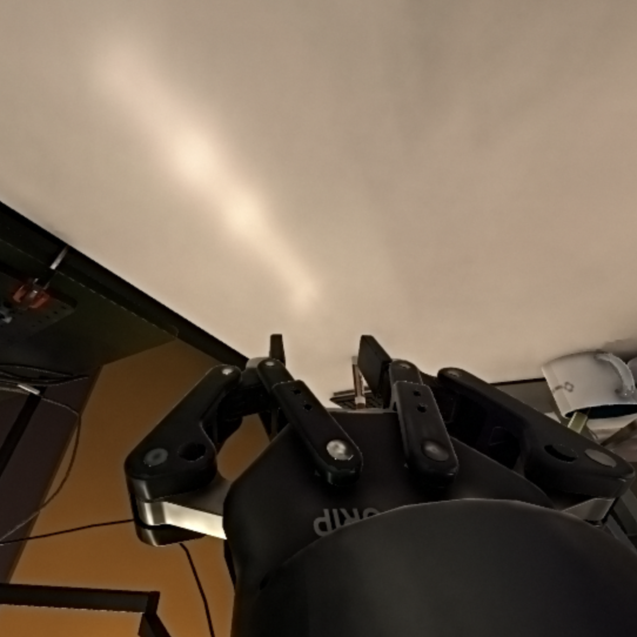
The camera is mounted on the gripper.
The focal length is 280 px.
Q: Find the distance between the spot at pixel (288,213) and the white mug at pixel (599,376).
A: 58.6 centimeters.
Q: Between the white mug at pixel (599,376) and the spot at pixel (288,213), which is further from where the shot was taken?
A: The white mug at pixel (599,376).
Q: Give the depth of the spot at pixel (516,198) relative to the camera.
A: 28.9 centimeters.
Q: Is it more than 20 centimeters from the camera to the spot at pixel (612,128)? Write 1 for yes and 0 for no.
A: 1
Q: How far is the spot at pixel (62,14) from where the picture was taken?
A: 14.7 centimeters.
